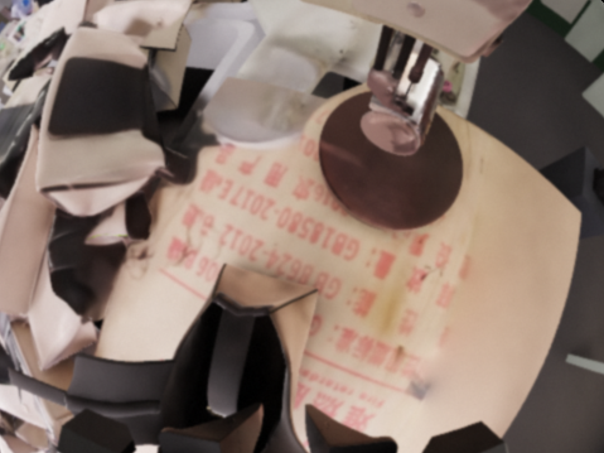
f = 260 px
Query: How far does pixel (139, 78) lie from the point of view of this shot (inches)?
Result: 11.2 in.
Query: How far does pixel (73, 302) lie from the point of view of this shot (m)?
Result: 0.219 m.
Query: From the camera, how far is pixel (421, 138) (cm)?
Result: 19.4 cm.
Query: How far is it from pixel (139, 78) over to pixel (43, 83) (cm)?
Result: 24.9 cm.
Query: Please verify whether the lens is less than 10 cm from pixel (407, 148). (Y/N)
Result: N.
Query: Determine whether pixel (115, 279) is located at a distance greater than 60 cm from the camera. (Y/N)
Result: N.
